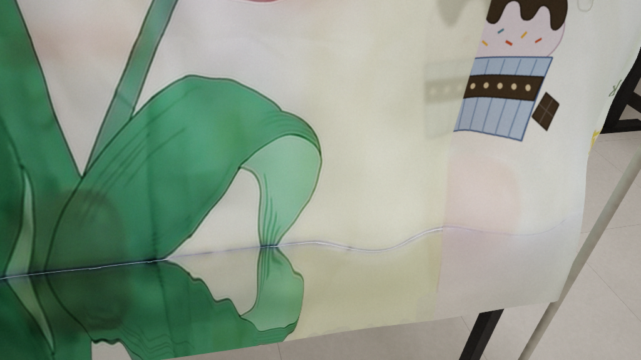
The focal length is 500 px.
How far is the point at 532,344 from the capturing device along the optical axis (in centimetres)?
110.4

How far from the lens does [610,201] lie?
861 millimetres

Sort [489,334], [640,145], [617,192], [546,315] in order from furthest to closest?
[489,334], [546,315], [617,192], [640,145]

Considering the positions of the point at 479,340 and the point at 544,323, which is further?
the point at 479,340

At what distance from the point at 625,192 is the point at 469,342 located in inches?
20.60

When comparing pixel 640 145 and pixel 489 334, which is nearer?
pixel 640 145

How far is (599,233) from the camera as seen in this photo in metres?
0.90

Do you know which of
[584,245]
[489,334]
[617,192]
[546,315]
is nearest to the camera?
[617,192]

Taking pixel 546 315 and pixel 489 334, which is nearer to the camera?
pixel 546 315

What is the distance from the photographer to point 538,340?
1.09m

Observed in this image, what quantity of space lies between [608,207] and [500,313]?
348 mm

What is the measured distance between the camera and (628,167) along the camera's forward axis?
82.0 centimetres

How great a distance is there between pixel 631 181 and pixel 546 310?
351mm

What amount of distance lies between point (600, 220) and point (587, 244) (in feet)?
0.19

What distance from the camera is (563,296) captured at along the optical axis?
100.3cm

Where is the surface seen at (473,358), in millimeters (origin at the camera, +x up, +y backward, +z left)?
(-427, -1187, -365)

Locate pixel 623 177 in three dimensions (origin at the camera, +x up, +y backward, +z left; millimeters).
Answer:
(5, -832, -507)

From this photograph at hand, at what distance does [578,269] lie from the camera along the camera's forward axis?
0.96 meters

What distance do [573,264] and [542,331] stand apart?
0.20 metres

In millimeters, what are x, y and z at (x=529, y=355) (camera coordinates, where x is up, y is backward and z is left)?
(-398, -1126, -473)

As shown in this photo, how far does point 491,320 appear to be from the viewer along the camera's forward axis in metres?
1.10

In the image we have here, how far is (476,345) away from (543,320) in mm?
170

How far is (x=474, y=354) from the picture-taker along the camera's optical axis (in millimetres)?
1176
